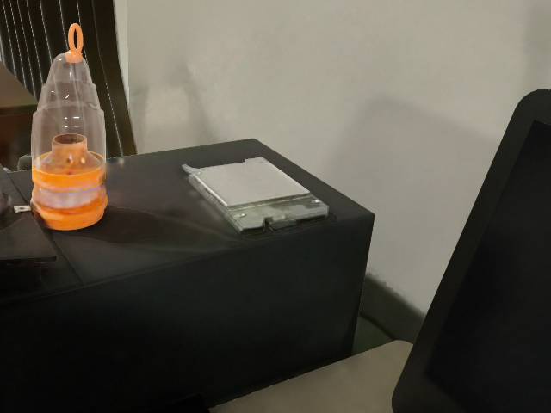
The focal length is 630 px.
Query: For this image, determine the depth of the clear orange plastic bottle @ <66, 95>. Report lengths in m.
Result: The clear orange plastic bottle @ <66, 95> has a depth from the camera of 0.428 m.
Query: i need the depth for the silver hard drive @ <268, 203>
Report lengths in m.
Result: The distance from the camera to the silver hard drive @ <268, 203> is 0.513 m.
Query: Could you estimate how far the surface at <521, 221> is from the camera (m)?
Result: Seen from the camera, the surface at <521, 221> lies at a depth of 0.397 m.
